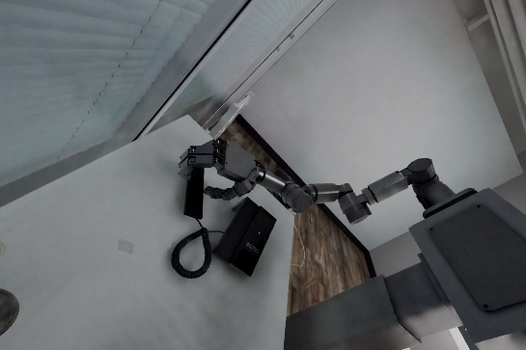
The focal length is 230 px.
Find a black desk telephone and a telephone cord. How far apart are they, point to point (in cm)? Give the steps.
Black desk telephone: pixel (236, 246), depth ~ 60.5 cm
Telephone cord: pixel (207, 264), depth ~ 49.7 cm
Offset across the image ~ 4.0 cm
Depth offset = 60.5 - 49.7 = 10.8 cm
Straight-line distance = sqrt(offset across the image**2 + depth offset**2) = sqrt(4.0**2 + 10.8**2) = 11.5 cm
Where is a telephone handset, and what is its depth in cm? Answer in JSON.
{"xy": [195, 210], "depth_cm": 56.4}
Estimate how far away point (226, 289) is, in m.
0.548
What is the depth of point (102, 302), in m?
0.358
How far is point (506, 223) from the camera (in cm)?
50.3
